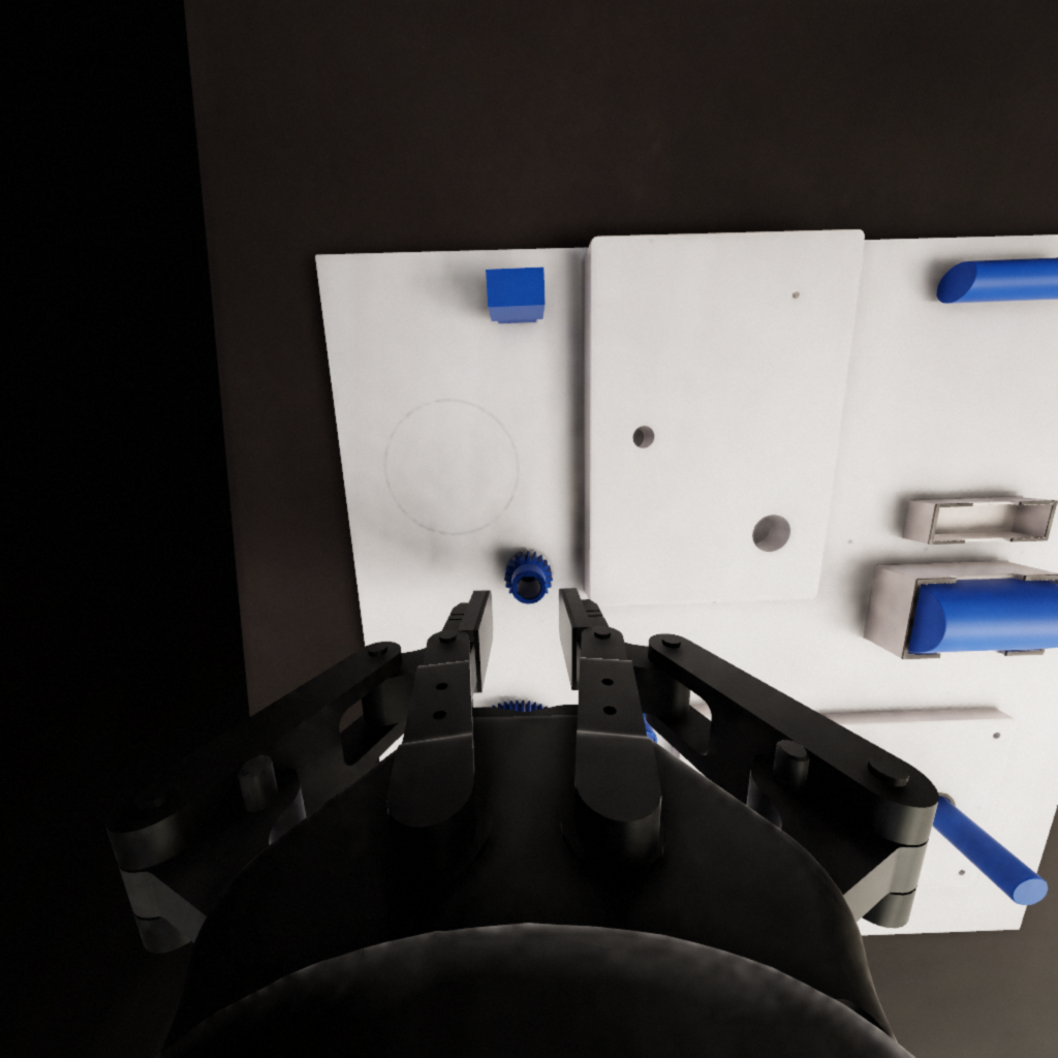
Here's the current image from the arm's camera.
sensor-to-slim blue bar at [1007, 286] distance: 15.1 cm
grip width for the blue block at [507, 288]: 2.1 cm
more distant: the small blue gear at [543, 569] or the blue block at [507, 288]: The small blue gear
